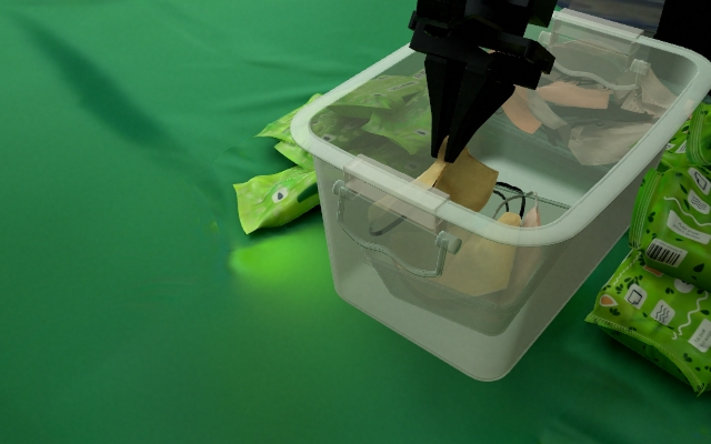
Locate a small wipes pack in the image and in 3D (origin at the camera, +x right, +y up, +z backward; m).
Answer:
(272,204), at (-0.085, 0.018, -0.738)

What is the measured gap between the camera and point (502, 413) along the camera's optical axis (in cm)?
56.4

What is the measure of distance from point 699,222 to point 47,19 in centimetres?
99.2

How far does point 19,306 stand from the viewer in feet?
2.173

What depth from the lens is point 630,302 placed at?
0.583 metres

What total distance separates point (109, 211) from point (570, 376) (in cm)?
49.1

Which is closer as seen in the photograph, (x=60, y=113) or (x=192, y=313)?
(x=192, y=313)

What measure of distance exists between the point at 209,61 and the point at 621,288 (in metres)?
0.663

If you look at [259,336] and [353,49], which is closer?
[259,336]

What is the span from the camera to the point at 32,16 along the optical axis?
114.3 centimetres

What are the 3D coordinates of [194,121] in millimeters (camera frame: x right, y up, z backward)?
(-200, 125, -897)

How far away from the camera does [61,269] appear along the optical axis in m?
0.699

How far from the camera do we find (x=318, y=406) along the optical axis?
573 millimetres

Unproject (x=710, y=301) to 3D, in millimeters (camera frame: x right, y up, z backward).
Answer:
(285, -64, -578)

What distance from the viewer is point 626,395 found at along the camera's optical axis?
0.575 meters

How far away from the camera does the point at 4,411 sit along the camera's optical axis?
0.576 meters

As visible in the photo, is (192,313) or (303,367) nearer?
(303,367)

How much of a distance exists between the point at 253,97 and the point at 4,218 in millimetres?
336
